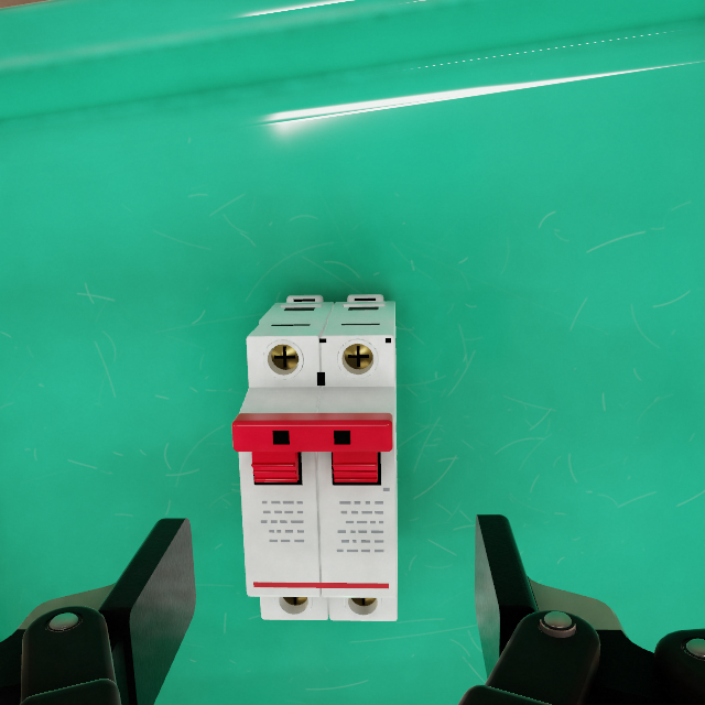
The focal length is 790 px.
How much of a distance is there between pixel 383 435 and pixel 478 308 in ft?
0.26

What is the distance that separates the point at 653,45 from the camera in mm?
215

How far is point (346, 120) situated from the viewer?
0.22m

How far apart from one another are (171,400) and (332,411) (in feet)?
0.28

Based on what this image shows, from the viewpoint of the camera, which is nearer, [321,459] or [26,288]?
[321,459]

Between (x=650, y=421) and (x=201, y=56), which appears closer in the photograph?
(x=201, y=56)

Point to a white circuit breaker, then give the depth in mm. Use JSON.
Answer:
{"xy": [300, 474], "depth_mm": 179}

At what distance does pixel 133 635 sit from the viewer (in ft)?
0.41

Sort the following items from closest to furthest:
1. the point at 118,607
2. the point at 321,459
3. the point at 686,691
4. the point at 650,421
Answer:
the point at 686,691
the point at 118,607
the point at 321,459
the point at 650,421

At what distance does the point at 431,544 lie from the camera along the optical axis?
25.2cm

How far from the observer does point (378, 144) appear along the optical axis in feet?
0.74

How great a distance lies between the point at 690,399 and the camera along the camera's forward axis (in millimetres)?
236

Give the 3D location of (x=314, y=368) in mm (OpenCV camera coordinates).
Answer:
(-9, 4, 190)

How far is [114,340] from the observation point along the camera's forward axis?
0.794ft

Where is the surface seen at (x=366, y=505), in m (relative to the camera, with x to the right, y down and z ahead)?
(0.003, 0.035, 0.180)

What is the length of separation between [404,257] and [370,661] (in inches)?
5.32

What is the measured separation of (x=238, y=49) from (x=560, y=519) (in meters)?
0.17

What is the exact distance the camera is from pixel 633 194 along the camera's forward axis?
0.22 metres
